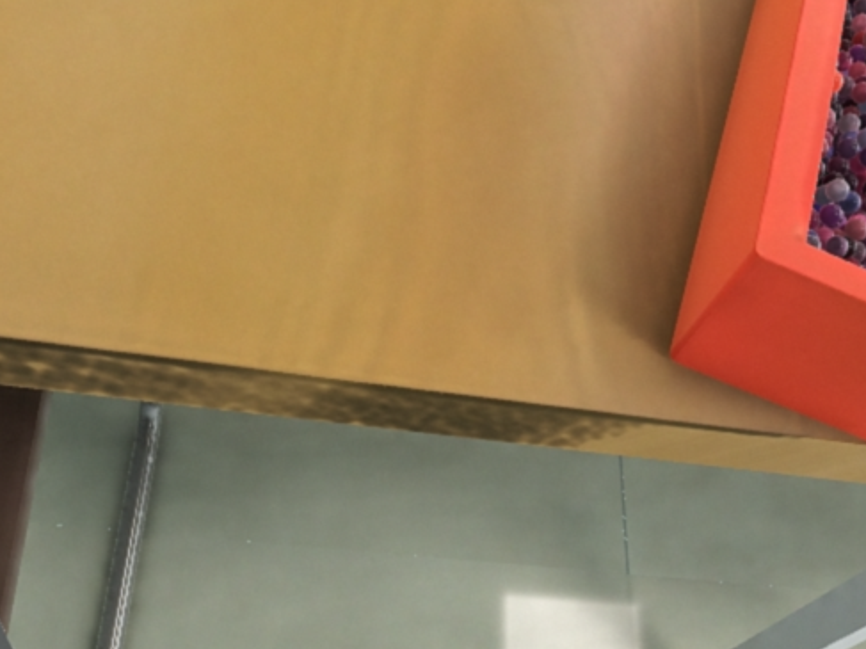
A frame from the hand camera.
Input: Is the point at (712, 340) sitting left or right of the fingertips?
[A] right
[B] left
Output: [A]
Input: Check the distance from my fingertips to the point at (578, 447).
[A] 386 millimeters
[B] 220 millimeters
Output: [B]
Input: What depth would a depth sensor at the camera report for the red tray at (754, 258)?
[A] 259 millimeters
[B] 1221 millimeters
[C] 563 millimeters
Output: [A]
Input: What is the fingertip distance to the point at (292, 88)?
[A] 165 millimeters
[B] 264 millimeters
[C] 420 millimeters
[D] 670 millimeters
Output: [B]
